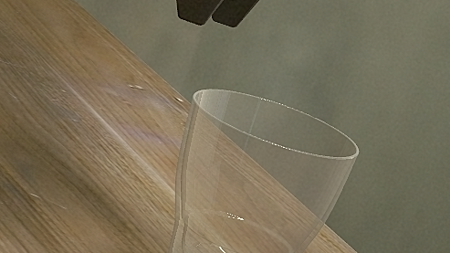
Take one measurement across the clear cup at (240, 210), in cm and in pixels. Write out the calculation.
Actual span ≈ 7.8 cm
Opposite edges: (175, 194), (319, 230)
Apparent span = √((319 − 175)² + (230 − 194)²) = 148 px
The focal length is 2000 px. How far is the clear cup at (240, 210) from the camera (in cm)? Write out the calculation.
Depth = focal length × actual span ÷ apparent span = 2000 × 7.8 ÷ 148 = 105.4 cm
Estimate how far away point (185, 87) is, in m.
2.135
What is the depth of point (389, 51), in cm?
223.2
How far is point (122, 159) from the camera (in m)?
1.292
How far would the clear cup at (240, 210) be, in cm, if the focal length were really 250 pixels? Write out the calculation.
Depth = focal length × actual span ÷ apparent span = 250 × 7.8 ÷ 148 = 13.2 cm
